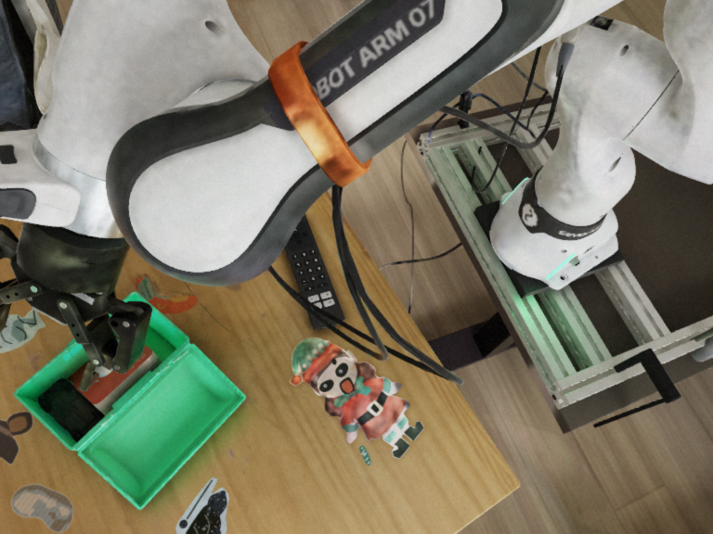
pixel (441, 161) depth estimate: 101 cm
true distance pixel (667, 98) to the green storage box at (188, 413): 60 cm
the green storage box at (188, 413) camera depth: 58 cm
depth reading for pixel (101, 358): 47 cm
pixel (532, 72) depth from viewpoint: 74 cm
depth of pixel (161, 53): 33 cm
pixel (298, 305) z-depth: 66 cm
